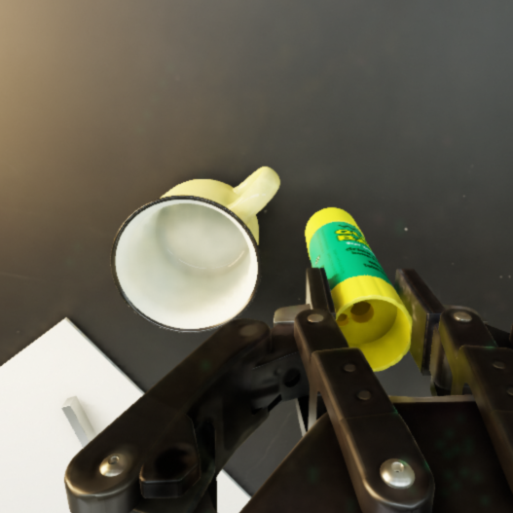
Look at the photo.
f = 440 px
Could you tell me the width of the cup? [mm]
Around 90 mm across.

